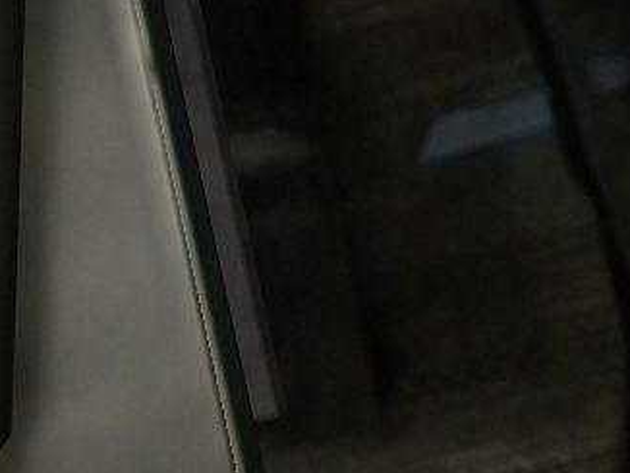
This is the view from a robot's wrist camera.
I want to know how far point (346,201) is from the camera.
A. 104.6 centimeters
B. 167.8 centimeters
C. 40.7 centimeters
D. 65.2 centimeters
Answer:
A. 104.6 centimeters
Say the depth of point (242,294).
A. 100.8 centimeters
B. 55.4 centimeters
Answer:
A. 100.8 centimeters
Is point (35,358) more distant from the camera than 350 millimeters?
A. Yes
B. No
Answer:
B. No
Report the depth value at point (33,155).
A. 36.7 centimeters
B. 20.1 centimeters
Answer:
B. 20.1 centimeters
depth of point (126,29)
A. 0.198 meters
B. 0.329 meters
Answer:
A. 0.198 meters
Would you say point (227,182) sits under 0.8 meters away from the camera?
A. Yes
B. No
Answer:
B. No
